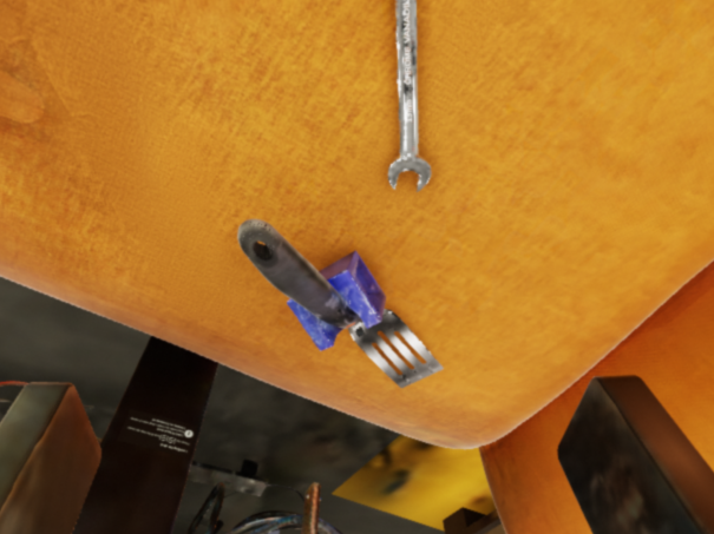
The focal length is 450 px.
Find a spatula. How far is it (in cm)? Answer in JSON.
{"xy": [316, 310], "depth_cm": 28.7}
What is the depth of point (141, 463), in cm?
39.3
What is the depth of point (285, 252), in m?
0.256
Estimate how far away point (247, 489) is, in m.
1.243
